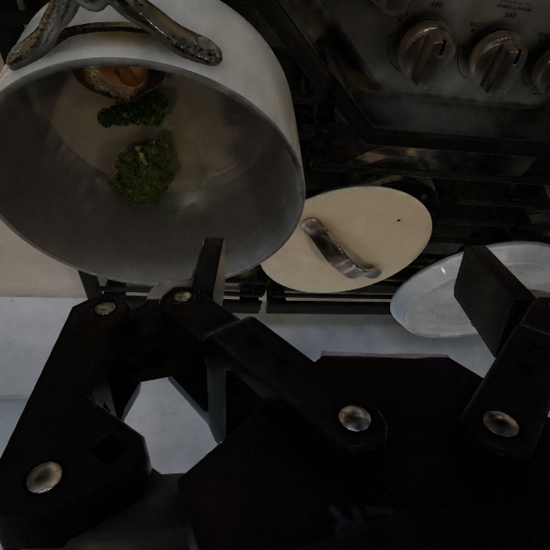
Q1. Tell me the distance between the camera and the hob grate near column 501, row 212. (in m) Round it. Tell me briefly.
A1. 0.52 m from the camera.

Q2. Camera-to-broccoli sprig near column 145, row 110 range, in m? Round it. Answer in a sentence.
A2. I'd say 0.30 m.

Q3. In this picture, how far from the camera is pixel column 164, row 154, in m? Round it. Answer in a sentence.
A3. It's roughly 0.35 m from the lens.

